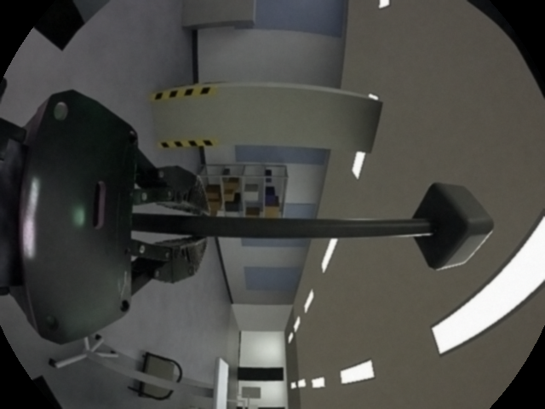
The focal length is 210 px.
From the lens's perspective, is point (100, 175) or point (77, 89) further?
point (77, 89)

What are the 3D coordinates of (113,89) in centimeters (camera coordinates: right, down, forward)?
(-137.8, -100.1, 120.2)

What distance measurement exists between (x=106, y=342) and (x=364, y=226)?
6.873 feet

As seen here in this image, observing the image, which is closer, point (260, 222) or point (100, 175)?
point (100, 175)

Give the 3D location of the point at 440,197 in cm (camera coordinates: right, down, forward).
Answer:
(18.1, -0.8, 16.9)

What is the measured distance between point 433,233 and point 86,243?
27.0cm

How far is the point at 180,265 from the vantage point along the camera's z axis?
0.423ft

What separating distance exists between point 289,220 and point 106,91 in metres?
1.94

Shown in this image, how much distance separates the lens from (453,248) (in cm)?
14.9

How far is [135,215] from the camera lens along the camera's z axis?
16.3 centimetres

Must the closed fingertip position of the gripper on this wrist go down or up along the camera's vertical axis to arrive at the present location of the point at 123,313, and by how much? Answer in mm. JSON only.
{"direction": "down", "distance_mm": 22}

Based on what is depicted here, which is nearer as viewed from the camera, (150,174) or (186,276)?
(150,174)

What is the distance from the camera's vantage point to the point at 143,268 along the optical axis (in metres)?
0.10

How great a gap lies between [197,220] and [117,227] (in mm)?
103

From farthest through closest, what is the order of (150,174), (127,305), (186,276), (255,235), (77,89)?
(77,89)
(255,235)
(186,276)
(150,174)
(127,305)

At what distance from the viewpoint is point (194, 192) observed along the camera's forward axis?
154mm

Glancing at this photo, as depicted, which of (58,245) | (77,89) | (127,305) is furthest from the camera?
(77,89)

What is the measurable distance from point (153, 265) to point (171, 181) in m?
0.05

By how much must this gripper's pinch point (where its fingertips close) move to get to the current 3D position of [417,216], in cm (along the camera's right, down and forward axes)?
(24.7, -0.8, 0.8)

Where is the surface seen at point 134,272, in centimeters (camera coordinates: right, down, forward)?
(-7.9, 3.9, 9.4)

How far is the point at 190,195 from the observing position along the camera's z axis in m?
0.15

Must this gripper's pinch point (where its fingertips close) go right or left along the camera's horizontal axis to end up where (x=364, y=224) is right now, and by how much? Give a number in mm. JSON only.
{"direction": "right", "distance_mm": 151}

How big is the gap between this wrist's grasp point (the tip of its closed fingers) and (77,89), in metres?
1.65

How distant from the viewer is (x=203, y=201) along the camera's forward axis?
0.17m

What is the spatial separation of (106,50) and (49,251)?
2026 mm

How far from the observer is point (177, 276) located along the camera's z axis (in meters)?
0.12

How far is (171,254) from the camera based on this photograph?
4.75 inches
